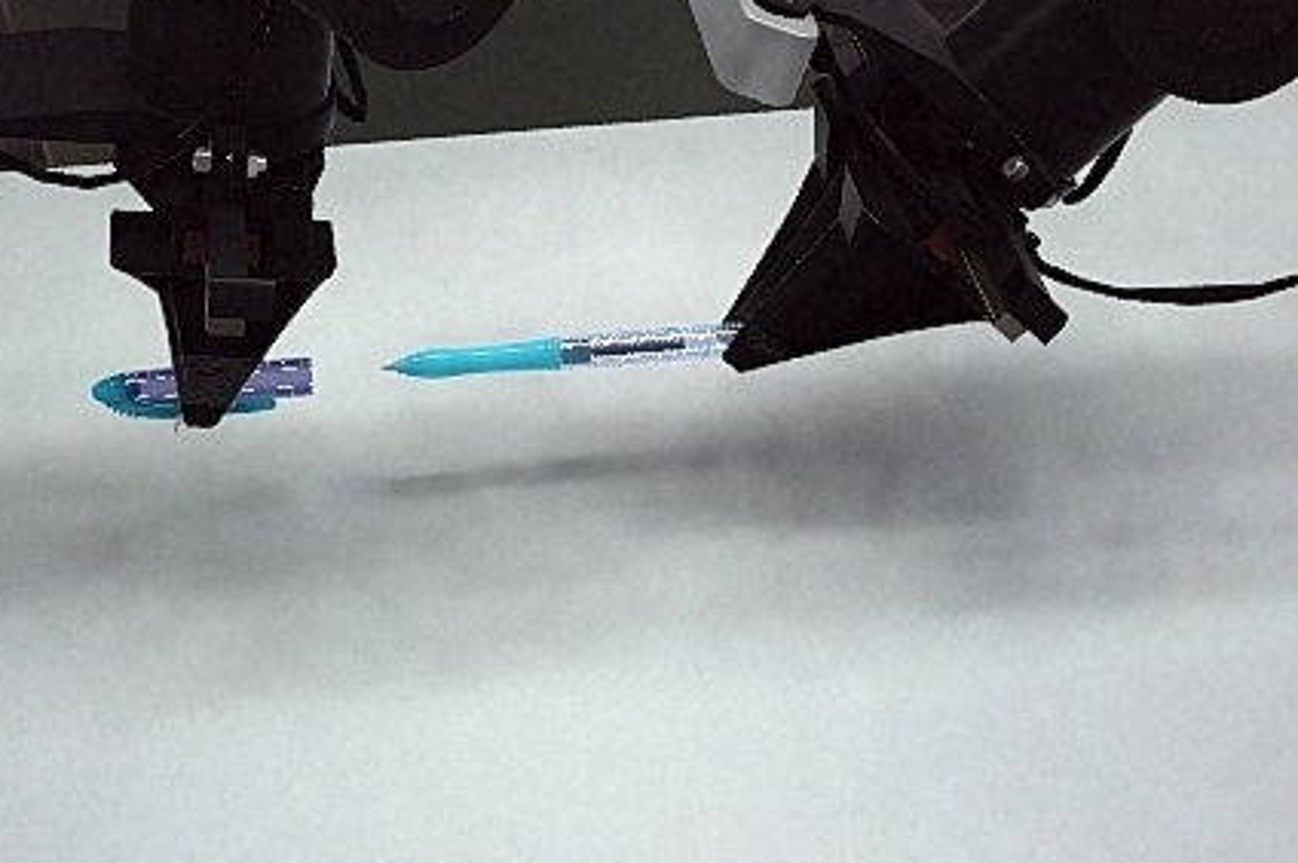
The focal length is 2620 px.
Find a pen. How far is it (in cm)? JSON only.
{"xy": [528, 359], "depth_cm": 80.4}
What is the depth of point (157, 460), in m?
0.841
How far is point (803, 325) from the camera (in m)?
0.807
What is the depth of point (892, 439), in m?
0.842
